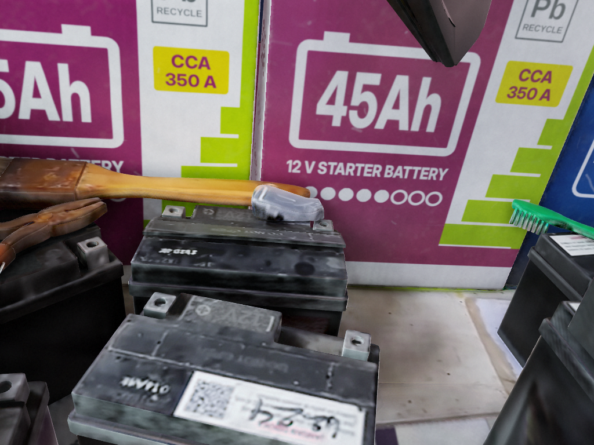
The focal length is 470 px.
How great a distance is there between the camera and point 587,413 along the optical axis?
191 mm

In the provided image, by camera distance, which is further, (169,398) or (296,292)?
(296,292)

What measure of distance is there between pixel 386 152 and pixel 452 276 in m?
0.13

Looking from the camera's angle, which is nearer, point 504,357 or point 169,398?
point 169,398

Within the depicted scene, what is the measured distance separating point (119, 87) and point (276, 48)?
95 millimetres

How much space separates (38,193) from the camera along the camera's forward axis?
0.856 feet

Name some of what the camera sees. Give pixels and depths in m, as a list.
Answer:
- pliers (35, 232): 0.236 m
- translucent plastic container (275, 202): 0.280 m

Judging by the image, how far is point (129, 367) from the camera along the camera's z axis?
0.18 meters

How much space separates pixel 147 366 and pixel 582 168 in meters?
0.32

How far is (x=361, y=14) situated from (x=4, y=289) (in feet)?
0.75

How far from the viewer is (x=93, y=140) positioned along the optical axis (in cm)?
29.3

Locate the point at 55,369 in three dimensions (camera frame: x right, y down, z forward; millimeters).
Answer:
(-131, 80, 256)

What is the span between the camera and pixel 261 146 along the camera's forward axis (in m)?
0.30

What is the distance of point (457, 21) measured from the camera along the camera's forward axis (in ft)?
0.35

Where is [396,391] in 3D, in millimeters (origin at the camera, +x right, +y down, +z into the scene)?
(62, 105, 294)

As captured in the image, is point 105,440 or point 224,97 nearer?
point 105,440

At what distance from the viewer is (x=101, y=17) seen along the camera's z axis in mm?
256

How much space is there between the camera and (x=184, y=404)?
17.2 cm
